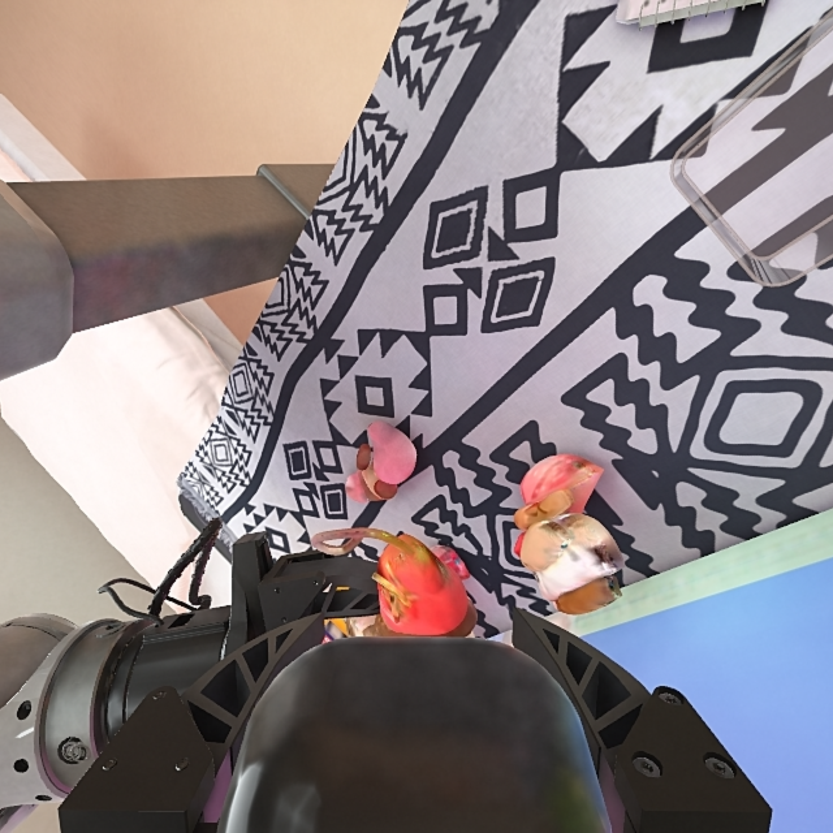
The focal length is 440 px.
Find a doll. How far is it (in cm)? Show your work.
Location: (385, 443)
Endpoints: (356, 455), (408, 477)
Span in pixels = √((408 - 356)² + (477 - 455)²) = 56 px
Actual span ≈ 6.6 cm
Distance from the camera = focal length · actual span / span in pixels = 440 · 6.6 / 56 = 51.9 cm
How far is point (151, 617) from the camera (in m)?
0.239
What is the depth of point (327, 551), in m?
0.180
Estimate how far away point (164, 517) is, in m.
1.550
